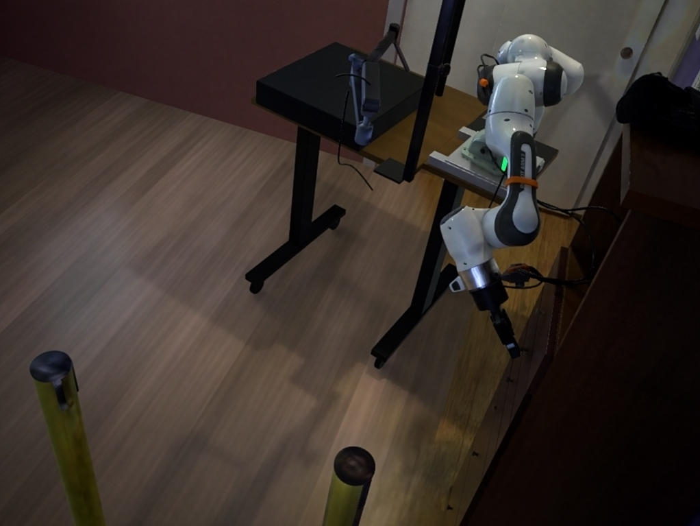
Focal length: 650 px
Q: Please tell me the depth of the yellow-green cylinder located at (340, 497) as seen from the camera. Measure in m. Answer in JSON.
A: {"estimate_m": 1.11}
Q: Is the spot at pixel (420, 133) at a shallower depth than the spot at pixel (88, 519)? Answer in JSON.
A: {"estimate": false}
Q: Please tell me whether the spot at pixel (629, 245) or the spot at pixel (239, 280) is farther from the camera. Answer in JSON.
A: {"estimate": "spot at pixel (239, 280)"}
